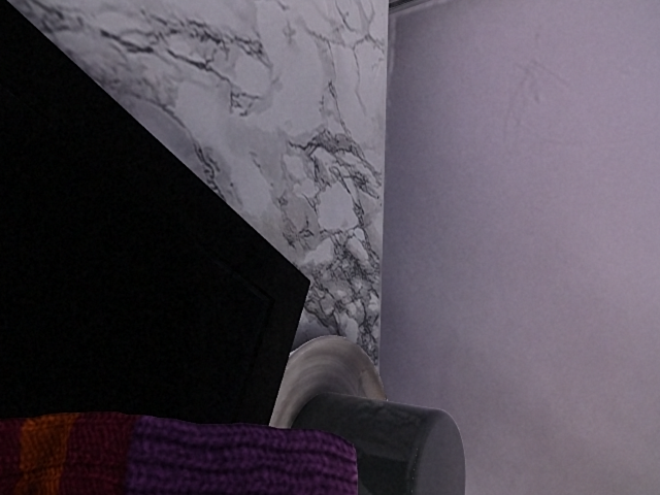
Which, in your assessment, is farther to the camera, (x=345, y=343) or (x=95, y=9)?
(x=345, y=343)

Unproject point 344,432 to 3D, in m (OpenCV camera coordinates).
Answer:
(0.009, 0.113, 0.329)

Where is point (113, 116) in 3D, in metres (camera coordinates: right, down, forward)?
(-0.061, -0.037, 0.148)

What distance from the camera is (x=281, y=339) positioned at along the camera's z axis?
0.204 m

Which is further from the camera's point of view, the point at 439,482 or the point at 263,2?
the point at 263,2

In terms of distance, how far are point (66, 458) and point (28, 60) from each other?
9.4 cm

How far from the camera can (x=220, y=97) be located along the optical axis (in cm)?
32.6

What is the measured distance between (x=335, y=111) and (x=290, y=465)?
1.227ft

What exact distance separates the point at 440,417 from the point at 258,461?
257 millimetres

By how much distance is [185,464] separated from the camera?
94 millimetres

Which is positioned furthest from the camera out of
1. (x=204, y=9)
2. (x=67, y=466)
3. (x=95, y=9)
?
(x=204, y=9)

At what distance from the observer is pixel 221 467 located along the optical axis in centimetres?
9.5

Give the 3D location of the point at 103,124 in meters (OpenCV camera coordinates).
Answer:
(-0.062, -0.034, 0.146)

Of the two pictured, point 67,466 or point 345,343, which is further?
point 345,343

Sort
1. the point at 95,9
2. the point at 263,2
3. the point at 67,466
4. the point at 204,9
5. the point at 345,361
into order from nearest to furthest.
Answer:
the point at 67,466 → the point at 95,9 → the point at 204,9 → the point at 263,2 → the point at 345,361

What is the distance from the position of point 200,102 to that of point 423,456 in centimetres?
24.1

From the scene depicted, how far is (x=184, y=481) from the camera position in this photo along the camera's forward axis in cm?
9.3

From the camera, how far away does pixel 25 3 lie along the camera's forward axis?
0.750ft

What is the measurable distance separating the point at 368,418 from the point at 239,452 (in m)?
0.249

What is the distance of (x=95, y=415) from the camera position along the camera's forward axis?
10.0 cm

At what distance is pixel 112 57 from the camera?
0.264 metres

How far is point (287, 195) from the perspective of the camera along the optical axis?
0.377 metres

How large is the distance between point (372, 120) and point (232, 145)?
19.6cm
